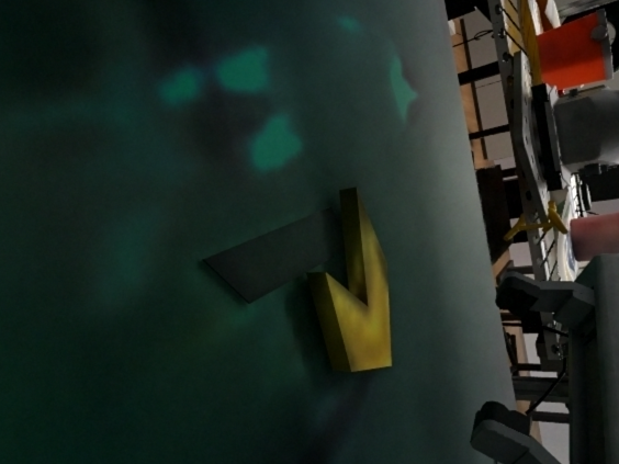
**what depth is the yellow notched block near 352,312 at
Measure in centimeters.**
Looks like 23.4 centimeters.

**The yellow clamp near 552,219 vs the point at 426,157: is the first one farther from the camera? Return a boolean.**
true

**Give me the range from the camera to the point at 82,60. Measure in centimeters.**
Looks like 14.3 centimeters.

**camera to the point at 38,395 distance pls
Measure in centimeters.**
Maybe 11.9 centimeters.

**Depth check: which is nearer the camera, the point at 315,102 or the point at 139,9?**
The point at 139,9 is the nearer one.

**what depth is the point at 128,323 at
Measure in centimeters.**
It's 14.3 centimeters away.

